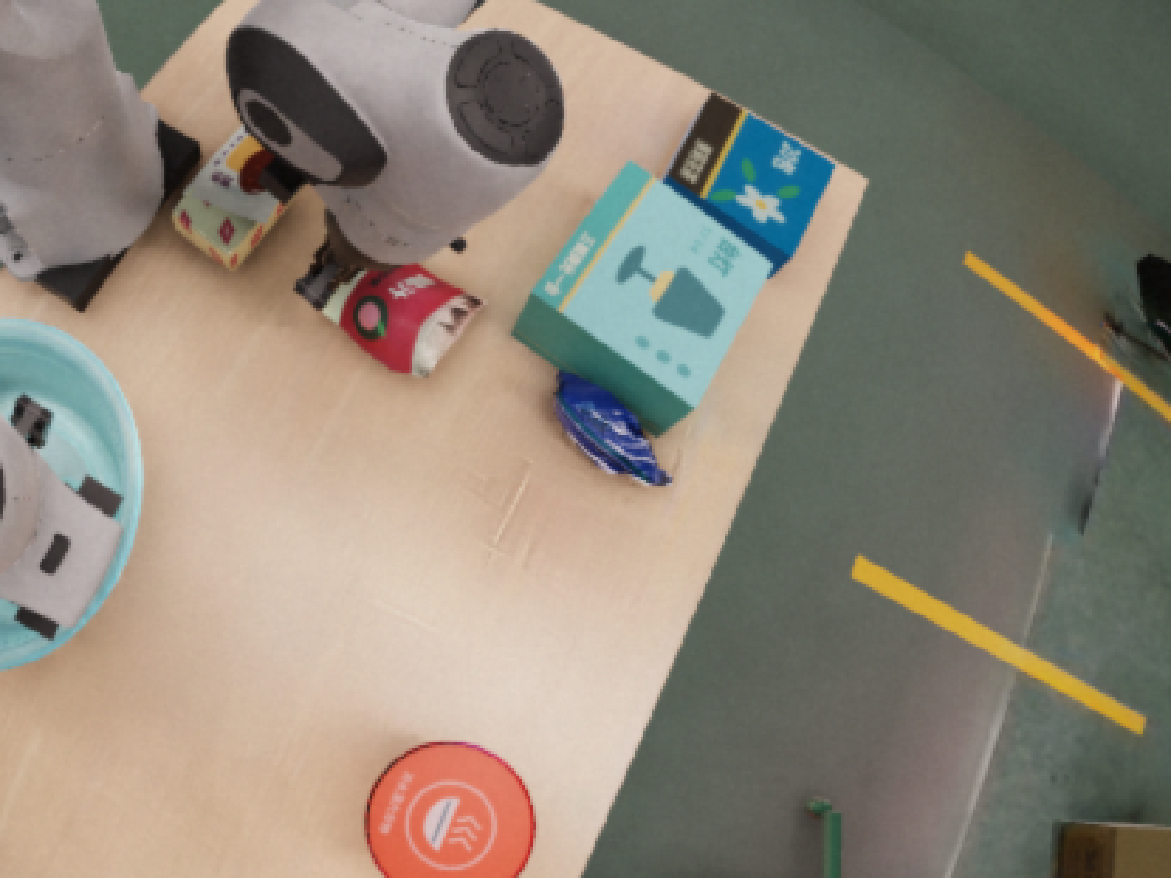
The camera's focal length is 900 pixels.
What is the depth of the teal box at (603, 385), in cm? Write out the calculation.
Physical size ≈ 15.1 cm
Endpoints: (516, 324), (668, 431)
Size in the image = √((668 − 516)² + (431 − 324)²) = 186 px
Distance from the camera = focal length × physical size ÷ size in the image = 900 × 15.1 ÷ 186 = 73.1 cm
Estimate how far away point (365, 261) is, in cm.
55.6
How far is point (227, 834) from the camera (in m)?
0.571
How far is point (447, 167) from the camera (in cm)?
40.6
